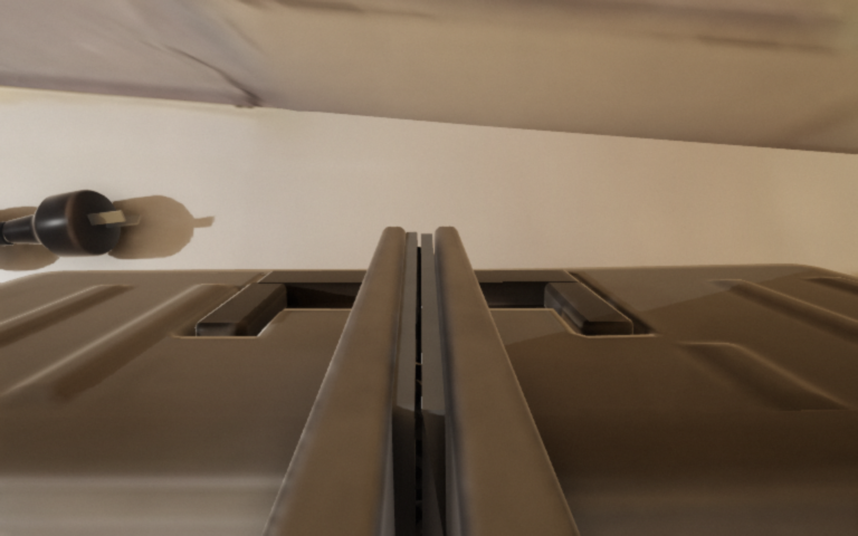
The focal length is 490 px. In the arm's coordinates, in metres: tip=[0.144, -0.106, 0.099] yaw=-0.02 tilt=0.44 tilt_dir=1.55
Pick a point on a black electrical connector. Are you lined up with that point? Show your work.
Black electrical connector: at (89, 216)
Spot straight below the gripper: (420, 293)
Offset right in the image ≈ -0.185 m
Offset up in the image ≈ 0.045 m
Image right, in the arm's axes = (cos(yaw), sin(yaw)) = (cos(-0.02), sin(-0.02)) = (1.000, -0.020)
Image up, in the arm's axes = (-sin(yaw), cos(yaw)) = (0.020, 1.000)
Move = offset right · image right + offset up · image up = -0.185 · (1.000, -0.020) + 0.045 · (0.020, 1.000) = (-0.184, 0.049) m
Goal = tip + move = (0.144, -0.106) + (-0.184, 0.049) = (-0.040, -0.057) m
Distance to move = √((-0.184)² + 0.049²) = 0.190 m
Lined up (within 0.02 m)? 0.190 ≥ 0.02, so no
